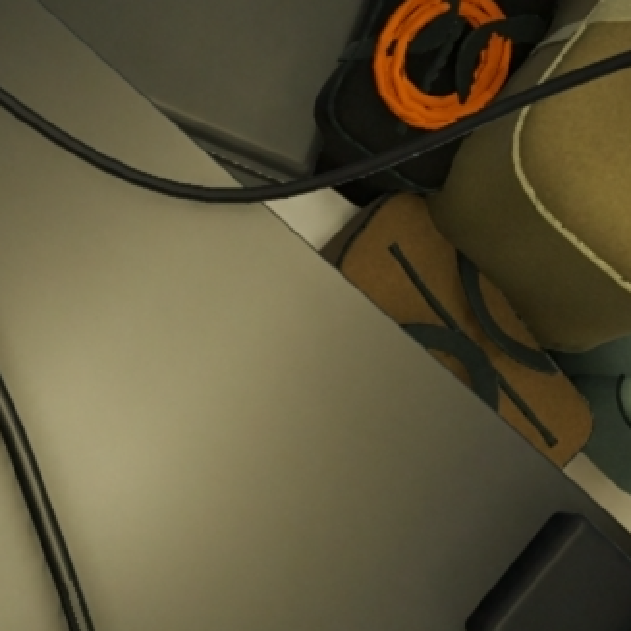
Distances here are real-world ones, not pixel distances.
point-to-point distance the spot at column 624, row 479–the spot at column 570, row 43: 39.9 centimeters
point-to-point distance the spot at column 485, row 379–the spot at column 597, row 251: 16.1 centimeters
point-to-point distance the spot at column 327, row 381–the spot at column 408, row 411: 2.8 centimeters
